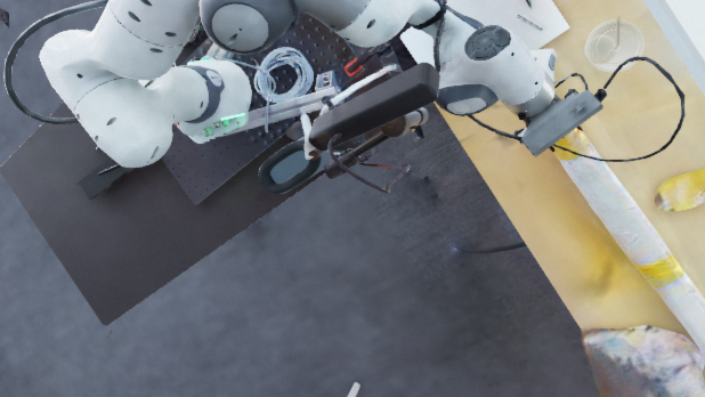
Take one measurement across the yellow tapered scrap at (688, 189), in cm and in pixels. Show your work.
True span ≈ 7.0 cm
Edges: (683, 174), (694, 207)
Apparent span = √((694 - 683)² + (207 - 174)²) = 35 px
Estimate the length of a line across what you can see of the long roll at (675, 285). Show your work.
True span ≈ 6.8 cm
Edges: (661, 297), (688, 277)
Apparent span = √((688 - 661)² + (297 - 277)²) = 34 px
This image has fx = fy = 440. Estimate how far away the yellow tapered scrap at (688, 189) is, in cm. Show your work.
Distance = focal length × true span / apparent span = 440 × 7.0 / 35 = 88.0 cm
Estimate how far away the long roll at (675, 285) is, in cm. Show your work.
Distance = focal length × true span / apparent span = 440 × 6.8 / 34 = 88.0 cm
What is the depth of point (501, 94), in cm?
74.5
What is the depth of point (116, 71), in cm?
63.8
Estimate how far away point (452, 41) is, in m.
0.787
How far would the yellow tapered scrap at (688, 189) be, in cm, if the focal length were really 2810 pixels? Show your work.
Distance = focal length × true span / apparent span = 2810 × 7.0 / 35 = 562.0 cm
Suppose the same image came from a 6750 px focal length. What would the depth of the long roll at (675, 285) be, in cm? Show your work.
Distance = focal length × true span / apparent span = 6750 × 6.8 / 34 = 1350.0 cm
